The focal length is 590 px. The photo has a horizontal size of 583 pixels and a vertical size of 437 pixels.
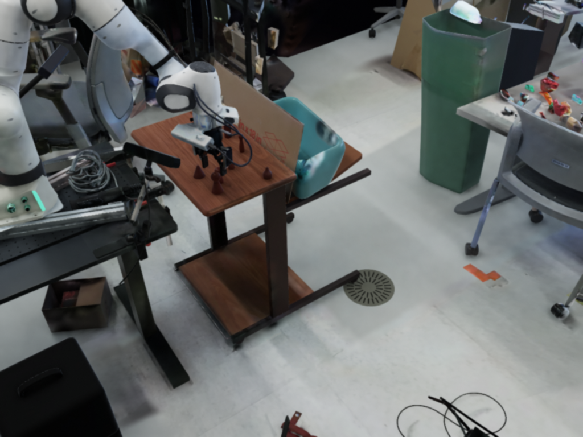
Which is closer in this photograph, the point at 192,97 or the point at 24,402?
the point at 24,402

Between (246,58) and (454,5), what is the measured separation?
1.086m

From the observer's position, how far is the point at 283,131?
1994 mm

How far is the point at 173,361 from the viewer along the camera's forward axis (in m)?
2.256

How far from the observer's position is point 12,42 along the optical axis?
4.793 feet

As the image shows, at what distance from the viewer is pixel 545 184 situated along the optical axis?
92.84 inches

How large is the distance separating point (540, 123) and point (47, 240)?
1755 mm

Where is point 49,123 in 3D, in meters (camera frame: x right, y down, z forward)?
(-1.078, -0.425, 2.623)

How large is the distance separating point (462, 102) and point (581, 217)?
794 mm

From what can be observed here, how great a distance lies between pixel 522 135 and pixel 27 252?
6.143 ft

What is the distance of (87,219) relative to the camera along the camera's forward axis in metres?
1.774

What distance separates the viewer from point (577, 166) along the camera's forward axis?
219.8cm

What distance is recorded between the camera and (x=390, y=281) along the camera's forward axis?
2598 millimetres

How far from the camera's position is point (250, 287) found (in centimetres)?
252.2

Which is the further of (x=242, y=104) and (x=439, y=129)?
(x=439, y=129)

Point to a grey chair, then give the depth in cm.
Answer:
(544, 178), 238.3 cm

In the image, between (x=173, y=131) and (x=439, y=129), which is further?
(x=439, y=129)

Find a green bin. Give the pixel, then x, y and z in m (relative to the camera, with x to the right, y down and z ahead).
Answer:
[457,78], at (0.754, -0.635, 2.673)

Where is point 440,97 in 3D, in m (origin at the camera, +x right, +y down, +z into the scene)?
(0.705, -0.575, 2.783)

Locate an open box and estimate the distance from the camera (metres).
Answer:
[90,294], 2.405 metres
